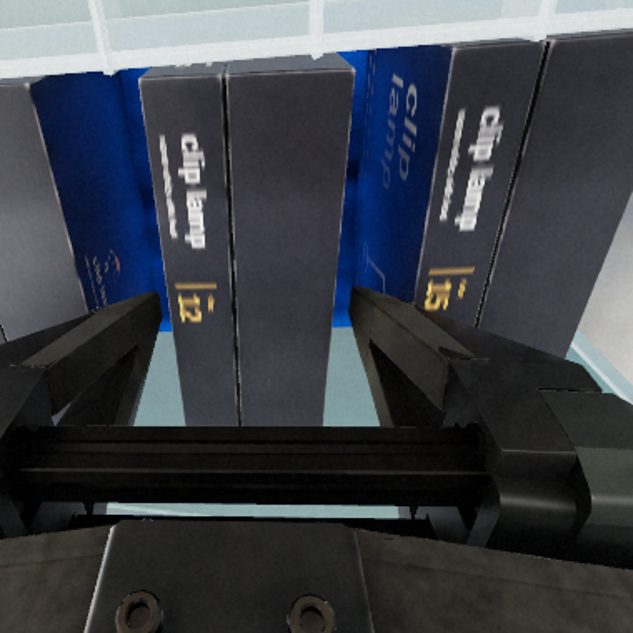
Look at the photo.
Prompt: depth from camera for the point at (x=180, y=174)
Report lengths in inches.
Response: 5

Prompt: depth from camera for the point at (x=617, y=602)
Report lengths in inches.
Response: 3

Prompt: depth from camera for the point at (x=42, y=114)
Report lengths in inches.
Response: 4

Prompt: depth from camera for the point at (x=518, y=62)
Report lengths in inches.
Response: 4

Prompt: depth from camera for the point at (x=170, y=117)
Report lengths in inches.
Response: 4

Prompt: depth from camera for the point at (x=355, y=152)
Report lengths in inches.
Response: 8

